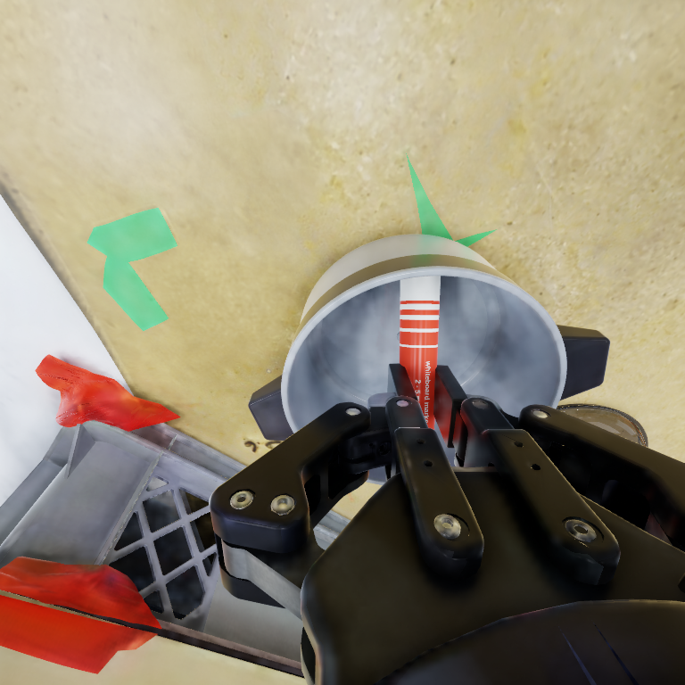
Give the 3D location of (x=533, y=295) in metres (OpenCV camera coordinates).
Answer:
(0.107, -0.026, 0.194)

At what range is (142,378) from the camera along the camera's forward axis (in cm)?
22.9

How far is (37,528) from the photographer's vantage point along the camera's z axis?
18.0 centimetres

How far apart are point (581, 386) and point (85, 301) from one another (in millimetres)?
262

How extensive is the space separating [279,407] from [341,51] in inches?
5.98

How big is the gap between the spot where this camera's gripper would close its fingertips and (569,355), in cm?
6.5

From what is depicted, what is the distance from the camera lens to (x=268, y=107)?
0.149m

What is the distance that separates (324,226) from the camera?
0.175 metres

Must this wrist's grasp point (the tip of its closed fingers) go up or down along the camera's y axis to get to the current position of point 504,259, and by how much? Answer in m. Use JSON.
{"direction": "up", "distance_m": 0.063}

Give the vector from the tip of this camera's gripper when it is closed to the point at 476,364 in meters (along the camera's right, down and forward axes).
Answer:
(0.047, -0.006, 0.045)

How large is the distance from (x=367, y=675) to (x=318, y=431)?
0.198 feet

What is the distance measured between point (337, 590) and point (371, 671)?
13 mm

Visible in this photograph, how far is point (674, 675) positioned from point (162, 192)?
0.206 metres

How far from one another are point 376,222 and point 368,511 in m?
0.137

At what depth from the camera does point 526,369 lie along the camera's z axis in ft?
0.576

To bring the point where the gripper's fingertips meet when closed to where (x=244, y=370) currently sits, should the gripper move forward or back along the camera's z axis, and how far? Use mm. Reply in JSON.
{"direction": "forward", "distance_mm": 56}

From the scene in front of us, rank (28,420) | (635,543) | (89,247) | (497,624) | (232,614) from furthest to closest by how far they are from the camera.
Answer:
1. (28,420)
2. (232,614)
3. (89,247)
4. (635,543)
5. (497,624)

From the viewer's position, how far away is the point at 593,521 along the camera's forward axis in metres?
0.069

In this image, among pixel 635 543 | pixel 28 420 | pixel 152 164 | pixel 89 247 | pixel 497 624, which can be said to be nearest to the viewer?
pixel 497 624

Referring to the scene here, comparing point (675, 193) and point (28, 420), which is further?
point (28, 420)

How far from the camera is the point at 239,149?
0.517 ft

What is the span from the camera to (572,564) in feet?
0.209

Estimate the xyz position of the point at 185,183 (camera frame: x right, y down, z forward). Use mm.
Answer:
(-75, -76, 165)

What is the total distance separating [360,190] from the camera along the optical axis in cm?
16.6

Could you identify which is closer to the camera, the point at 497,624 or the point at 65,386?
the point at 497,624

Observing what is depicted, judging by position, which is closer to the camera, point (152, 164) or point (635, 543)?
point (635, 543)

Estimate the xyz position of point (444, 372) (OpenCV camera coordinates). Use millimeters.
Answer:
(46, 13, 155)
